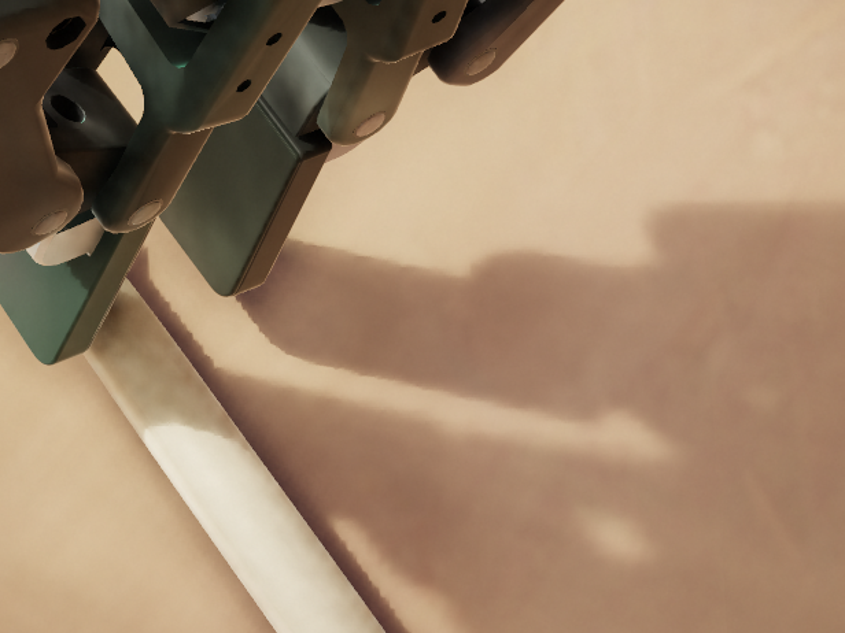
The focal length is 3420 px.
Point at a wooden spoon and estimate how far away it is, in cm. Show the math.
Position in the image: (317, 604)
Endpoints: (242, 582), (312, 532)
Size in the image = sqrt((312 - 242)^2 + (582 - 532)^2) = 86 px
True size: about 1.2 cm
Distance from the camera = focal length * true size / size in the image = 3420 * 1.2 / 86 = 47.7 cm
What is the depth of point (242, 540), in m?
0.495
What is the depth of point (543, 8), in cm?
48.8
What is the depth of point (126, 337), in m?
0.506
